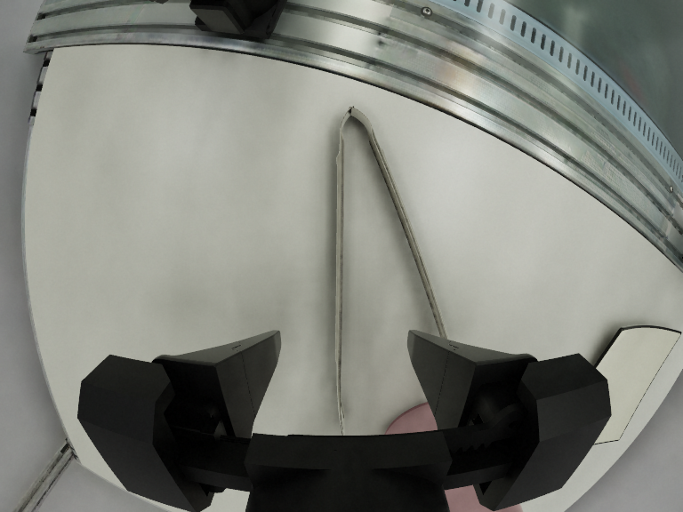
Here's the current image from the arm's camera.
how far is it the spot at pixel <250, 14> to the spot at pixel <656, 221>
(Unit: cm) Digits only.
45.4

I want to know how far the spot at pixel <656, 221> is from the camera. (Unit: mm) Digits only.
215

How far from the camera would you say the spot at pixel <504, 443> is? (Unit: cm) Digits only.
8.0

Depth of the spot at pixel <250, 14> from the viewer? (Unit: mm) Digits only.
152

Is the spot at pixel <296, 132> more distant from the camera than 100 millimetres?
yes

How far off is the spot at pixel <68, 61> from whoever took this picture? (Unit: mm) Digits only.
167

